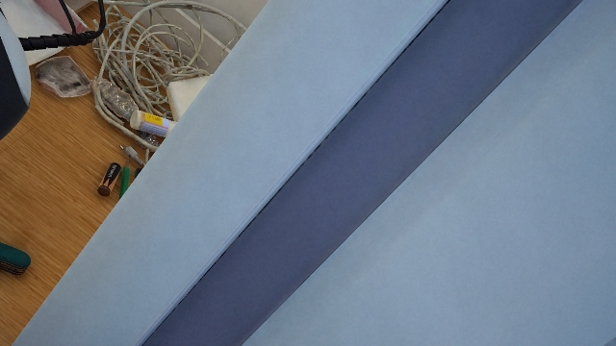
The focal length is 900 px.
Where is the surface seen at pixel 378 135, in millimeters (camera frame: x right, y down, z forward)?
(36, -19, 453)

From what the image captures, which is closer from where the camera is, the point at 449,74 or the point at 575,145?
the point at 575,145

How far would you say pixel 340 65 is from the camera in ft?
1.427

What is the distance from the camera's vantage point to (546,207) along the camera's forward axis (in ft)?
1.329

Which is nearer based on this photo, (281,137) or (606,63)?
(606,63)

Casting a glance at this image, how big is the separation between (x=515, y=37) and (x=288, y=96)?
4.55 inches

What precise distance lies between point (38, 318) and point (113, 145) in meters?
0.490

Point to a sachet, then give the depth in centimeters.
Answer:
(64, 73), 109.3 centimeters

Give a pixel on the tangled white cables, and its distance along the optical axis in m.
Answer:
[149,6], 1.140 m

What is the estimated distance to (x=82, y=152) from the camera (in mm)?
1024

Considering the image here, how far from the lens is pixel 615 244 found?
1.276 ft

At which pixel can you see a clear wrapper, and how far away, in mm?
[124, 111], 1091 mm

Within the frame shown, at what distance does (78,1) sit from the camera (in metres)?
1.191

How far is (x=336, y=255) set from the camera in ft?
1.606

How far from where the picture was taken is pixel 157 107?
117.1cm

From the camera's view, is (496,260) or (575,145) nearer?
(575,145)

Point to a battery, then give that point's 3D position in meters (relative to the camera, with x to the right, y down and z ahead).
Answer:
[108, 183], at (-0.221, 0.011, 0.995)

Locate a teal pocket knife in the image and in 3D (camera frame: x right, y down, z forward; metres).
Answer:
[16, 263], at (-0.272, 0.085, 0.841)

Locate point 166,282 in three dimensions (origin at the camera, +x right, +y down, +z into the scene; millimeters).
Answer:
(-82, 63, 524)

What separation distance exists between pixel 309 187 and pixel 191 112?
78mm

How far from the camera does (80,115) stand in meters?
1.066

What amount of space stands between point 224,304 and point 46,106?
0.592 metres

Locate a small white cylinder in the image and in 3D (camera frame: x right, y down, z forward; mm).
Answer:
(148, 126), at (-192, -56, 1083)
